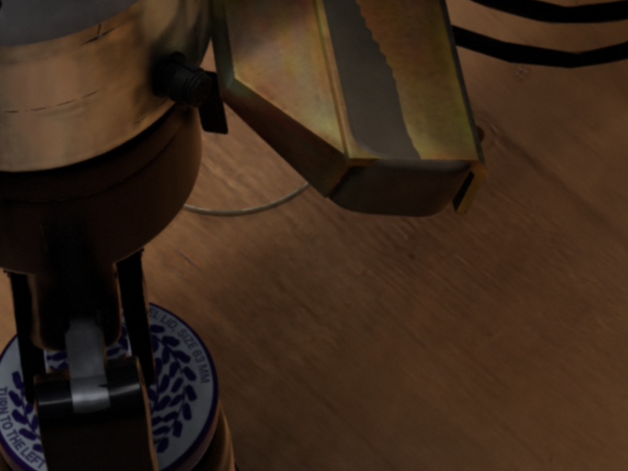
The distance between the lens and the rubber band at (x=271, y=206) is forty-five inches.
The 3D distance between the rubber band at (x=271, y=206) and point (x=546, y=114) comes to four inches.
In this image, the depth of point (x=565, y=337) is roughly forty-four inches.
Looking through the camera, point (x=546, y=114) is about forty-six inches away.
